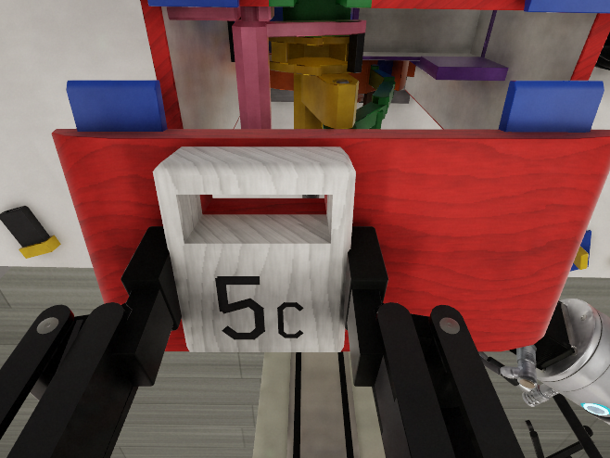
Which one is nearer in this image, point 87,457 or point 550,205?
point 87,457

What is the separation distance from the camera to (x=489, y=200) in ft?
0.30

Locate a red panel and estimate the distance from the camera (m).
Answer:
(509,228), 0.096 m

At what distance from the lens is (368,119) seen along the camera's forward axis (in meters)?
0.17

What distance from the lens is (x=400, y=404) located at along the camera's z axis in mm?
56

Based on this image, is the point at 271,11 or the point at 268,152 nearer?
the point at 268,152

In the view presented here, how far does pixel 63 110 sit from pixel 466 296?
403 mm

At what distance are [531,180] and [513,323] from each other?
0.05m

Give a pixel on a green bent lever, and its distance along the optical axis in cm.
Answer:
(381, 97), 17.4 cm

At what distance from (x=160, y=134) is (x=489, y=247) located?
91mm

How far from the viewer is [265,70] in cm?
13.1

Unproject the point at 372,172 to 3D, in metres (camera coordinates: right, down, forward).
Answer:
(0.017, -0.014, 0.089)

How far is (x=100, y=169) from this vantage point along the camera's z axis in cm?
8.9

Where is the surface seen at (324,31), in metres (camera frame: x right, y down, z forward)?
(0.007, -0.073, 0.133)

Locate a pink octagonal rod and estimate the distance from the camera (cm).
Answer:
[255,43], 12.4 cm

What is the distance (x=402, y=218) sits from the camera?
0.309ft

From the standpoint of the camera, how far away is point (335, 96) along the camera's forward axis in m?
0.14

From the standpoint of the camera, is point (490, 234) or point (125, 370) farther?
point (490, 234)

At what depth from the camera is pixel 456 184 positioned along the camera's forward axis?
9.0 centimetres

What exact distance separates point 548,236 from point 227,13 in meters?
0.12
